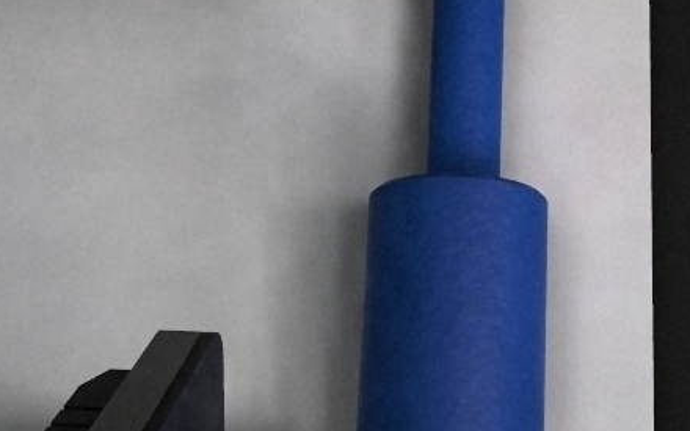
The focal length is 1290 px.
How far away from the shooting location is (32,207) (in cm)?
25.8

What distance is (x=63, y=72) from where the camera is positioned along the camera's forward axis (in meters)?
0.265

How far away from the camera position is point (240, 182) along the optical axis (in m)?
0.256

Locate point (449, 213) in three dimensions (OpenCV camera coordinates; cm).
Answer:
(1.8, 0.0, 21.8)

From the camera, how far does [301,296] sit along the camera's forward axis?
0.250m

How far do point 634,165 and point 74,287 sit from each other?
0.112m

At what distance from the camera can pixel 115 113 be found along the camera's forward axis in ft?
0.860

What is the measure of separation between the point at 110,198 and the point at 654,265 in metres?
0.108

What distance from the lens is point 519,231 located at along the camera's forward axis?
22.0 centimetres

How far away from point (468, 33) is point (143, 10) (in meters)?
0.069

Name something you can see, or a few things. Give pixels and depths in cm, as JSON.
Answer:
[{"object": "thin blue rod", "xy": [455, 38], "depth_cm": 24.6}]

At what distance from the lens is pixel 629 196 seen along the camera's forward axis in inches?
9.83

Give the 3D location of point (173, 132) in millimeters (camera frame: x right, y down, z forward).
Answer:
(-34, -17, 260)

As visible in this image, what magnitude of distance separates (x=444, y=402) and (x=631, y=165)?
70mm

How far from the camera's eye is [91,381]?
14.6 cm
